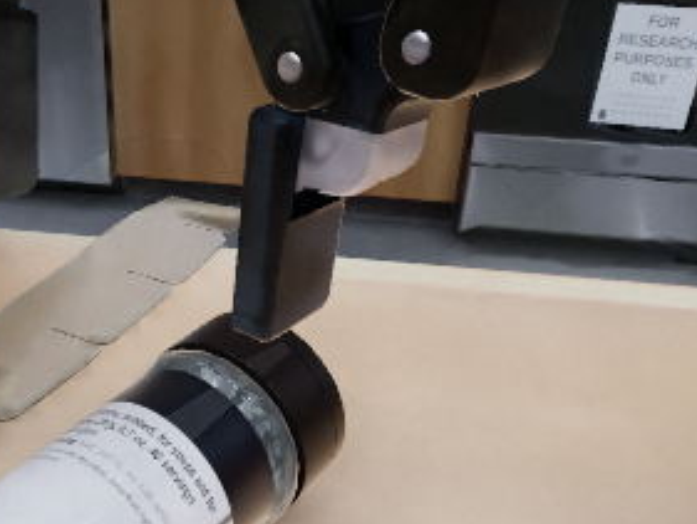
How much further away from here is the spot at pixel column 296, row 329 than the spot at pixel column 127, row 440?
A) 58.7 cm
B) 12.6 cm
C) 27.2 cm
B
Of the spot at pixel column 621, row 326 and the jar seen at column 137, row 487, which is a longer way from the camera?
A) the jar seen at column 137, row 487
B) the spot at pixel column 621, row 326
B
How far is the spot at pixel column 45, row 247 from me, looking through this camera?
A) 35.1 cm
B) 72.4 cm
A
Find the distance between the spot at pixel column 132, row 425 and the camera.
A) 19.3 cm
B) 10.4 cm
C) 5.6 cm
D) 36.0 cm
A
